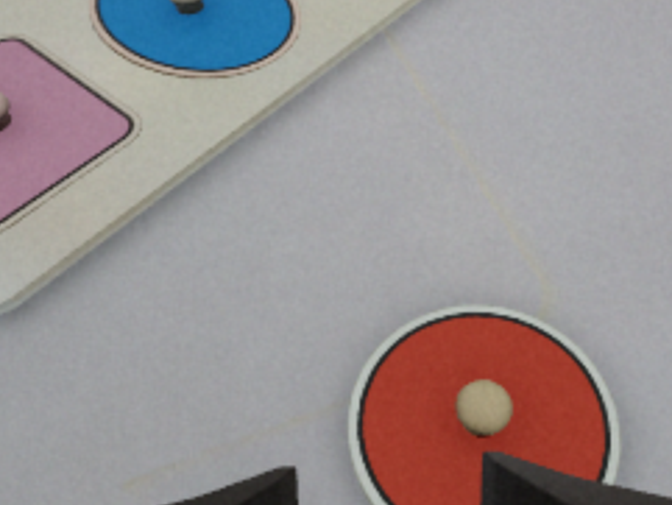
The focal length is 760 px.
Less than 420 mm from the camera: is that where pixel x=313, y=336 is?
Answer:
Yes
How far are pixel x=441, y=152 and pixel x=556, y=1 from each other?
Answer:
Straight line: 91 mm.
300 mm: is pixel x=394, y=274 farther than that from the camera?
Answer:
No
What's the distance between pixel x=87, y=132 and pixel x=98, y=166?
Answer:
15 mm
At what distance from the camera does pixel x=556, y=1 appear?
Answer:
It's roughly 283 mm from the lens.
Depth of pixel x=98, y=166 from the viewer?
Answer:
241 mm.
